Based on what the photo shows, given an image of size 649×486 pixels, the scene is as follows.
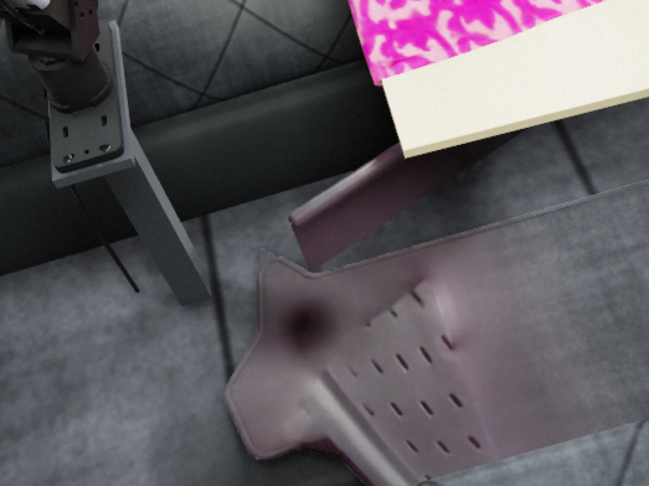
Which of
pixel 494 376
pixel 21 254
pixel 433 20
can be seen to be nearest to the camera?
pixel 433 20

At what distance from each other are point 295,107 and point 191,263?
0.254 meters

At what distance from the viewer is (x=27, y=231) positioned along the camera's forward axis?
1343mm

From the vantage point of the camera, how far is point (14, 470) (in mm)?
1218

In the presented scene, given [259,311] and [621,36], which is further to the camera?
[259,311]

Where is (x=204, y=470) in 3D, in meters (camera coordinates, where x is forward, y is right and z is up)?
(1.168, -0.144, -0.273)

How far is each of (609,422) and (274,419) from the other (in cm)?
39.1

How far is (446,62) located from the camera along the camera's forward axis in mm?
950

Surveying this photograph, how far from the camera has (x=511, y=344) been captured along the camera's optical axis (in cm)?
117.9

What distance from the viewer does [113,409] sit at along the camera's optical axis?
1.240 metres

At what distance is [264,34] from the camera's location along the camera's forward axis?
1232 millimetres

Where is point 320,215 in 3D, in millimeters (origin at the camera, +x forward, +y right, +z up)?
(1209, -5, 35)

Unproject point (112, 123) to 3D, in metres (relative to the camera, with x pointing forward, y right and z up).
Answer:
(0.964, -0.210, 0.118)

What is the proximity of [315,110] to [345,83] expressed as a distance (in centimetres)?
5.4

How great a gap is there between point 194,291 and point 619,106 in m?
0.648

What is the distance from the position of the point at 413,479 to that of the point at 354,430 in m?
0.094

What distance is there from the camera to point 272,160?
133.8 cm

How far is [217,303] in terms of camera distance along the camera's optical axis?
130.4 centimetres

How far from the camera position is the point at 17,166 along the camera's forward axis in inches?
51.74

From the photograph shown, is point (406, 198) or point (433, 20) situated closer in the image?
point (433, 20)

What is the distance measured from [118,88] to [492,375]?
54.4 cm

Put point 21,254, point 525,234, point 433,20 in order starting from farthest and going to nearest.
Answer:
1. point 21,254
2. point 525,234
3. point 433,20

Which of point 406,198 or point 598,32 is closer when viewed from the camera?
point 598,32
